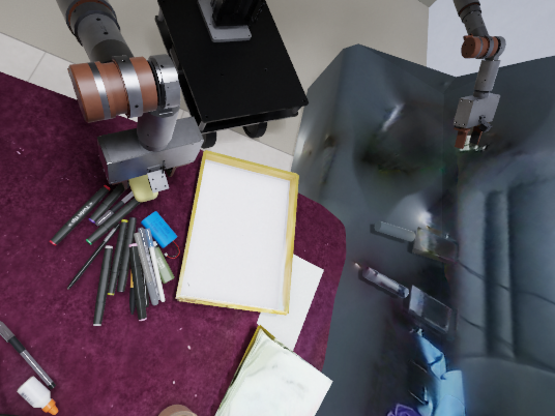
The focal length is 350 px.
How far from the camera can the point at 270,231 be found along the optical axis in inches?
30.66

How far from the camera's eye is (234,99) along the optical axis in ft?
4.146

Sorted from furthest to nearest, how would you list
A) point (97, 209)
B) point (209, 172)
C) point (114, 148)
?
point (209, 172)
point (97, 209)
point (114, 148)

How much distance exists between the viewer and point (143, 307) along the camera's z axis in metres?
0.619

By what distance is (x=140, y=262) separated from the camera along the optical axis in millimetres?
646

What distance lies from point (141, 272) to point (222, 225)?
0.618ft

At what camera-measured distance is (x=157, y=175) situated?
1.815 ft

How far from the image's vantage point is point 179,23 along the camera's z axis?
1250 mm

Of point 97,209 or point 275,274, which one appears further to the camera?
point 275,274

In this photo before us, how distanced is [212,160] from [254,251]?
21.9 cm

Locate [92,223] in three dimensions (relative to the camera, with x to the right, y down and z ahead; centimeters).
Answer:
(-34.7, 2.8, 63.0)

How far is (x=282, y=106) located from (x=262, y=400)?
3.419 ft

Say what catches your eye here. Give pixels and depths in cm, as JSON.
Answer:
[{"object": "shallow rectangular tray", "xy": [259, 274], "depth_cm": 74.0}, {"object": "thin black pen", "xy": [86, 265], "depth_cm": 60.5}]

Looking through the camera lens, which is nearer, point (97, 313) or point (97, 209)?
point (97, 313)

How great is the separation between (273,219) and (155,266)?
0.911 ft

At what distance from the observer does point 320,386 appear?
68.0 cm

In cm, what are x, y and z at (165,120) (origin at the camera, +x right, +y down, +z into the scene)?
(-13.5, -10.5, 40.5)

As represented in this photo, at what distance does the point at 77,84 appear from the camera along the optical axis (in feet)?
1.004
